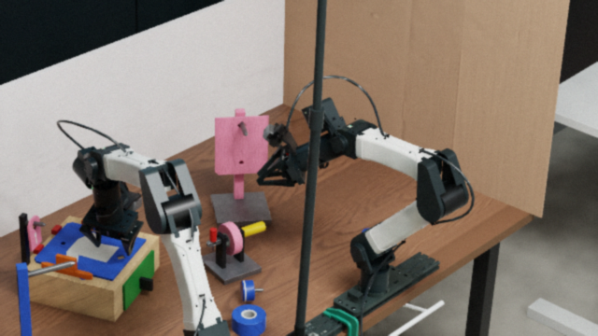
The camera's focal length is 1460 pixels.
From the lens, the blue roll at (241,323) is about 3.06 m away.
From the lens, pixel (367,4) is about 3.65 m away.
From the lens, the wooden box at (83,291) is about 3.10 m away.
